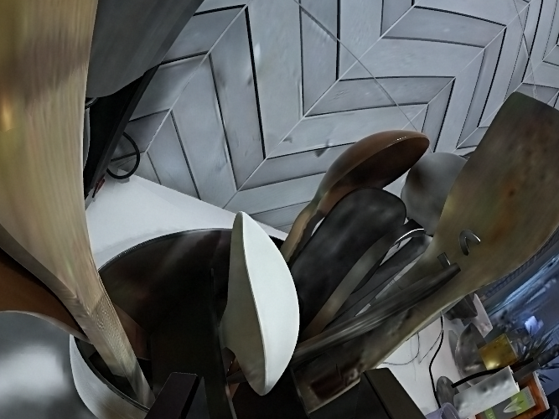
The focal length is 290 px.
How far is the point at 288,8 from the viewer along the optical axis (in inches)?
10.27

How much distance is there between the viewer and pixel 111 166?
1.097 feet

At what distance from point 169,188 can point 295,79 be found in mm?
226

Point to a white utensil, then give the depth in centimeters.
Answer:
(270, 323), 8.7 centimeters

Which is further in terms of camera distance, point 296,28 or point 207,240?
point 296,28

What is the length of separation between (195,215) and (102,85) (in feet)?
0.926

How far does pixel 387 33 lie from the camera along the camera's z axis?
0.303 m

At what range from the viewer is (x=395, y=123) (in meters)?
0.411

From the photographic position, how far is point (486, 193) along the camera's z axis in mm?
115

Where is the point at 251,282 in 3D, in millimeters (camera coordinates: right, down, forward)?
(-9, 23, 88)

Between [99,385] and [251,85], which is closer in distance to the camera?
[99,385]

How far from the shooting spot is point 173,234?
133mm

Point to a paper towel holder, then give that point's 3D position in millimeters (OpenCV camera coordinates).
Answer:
(507, 387), at (510, 384, 409)

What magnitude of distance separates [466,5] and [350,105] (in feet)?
0.799

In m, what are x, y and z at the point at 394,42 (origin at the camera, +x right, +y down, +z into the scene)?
(0.149, -0.218, 0.313)

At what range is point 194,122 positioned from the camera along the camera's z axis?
1.090 ft

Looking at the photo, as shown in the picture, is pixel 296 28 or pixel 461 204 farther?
pixel 296 28

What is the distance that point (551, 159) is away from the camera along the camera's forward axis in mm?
91

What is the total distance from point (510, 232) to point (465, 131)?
0.466 metres
